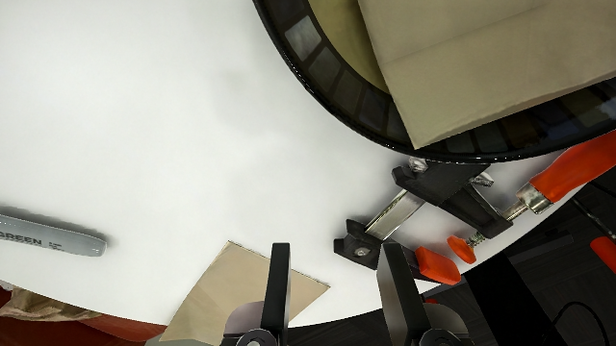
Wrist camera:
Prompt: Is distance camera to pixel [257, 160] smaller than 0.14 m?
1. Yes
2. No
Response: 2

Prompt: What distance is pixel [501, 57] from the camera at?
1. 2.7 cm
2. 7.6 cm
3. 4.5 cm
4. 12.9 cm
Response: 4

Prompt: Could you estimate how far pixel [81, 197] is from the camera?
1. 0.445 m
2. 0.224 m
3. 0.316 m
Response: 2

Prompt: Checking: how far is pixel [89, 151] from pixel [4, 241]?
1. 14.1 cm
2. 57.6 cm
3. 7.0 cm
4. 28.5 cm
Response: 1

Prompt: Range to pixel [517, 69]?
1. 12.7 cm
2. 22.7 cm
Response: 1

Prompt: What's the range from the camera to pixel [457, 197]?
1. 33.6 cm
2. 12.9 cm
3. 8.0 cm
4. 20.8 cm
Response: 4

